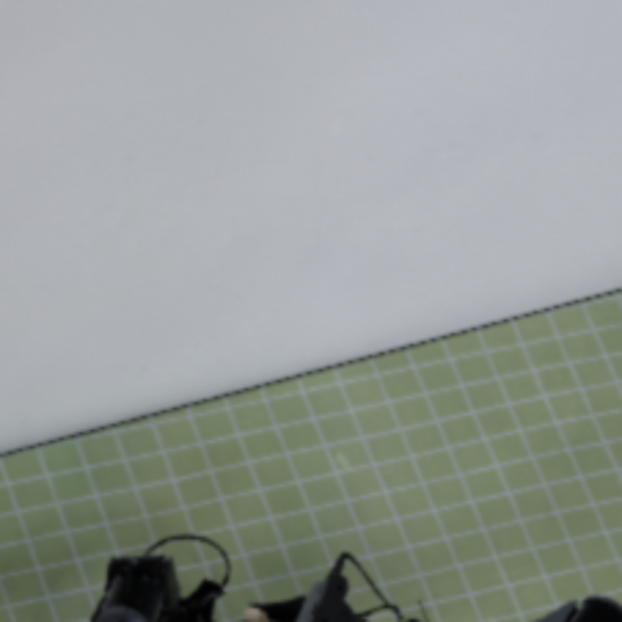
(1) From the camera, how far is the surface at [315, 455] (metres)? No need to be exact.
Solution: ~4.7 m.
(2) how far away is the surface at [86, 546] from the camera in this shot
Answer in metres. No need to be exact.
Solution: ~4.6 m.
(3) From where this photo was taken, how far away is the surface at [348, 436] (metres)? No need to be exact.
Solution: ~4.8 m.
(4) camera to the surface at [103, 557] distance pls
Answer in metres. No need to be exact.
Solution: ~4.6 m.
(5) If I'm looking through this camera, how far away is the surface at [551, 496] (metres)? No need to be exact.
Solution: ~4.7 m.
(6) What is the depth value of the surface at [15, 491] (metres)? No need to be exact.
Solution: ~4.6 m.
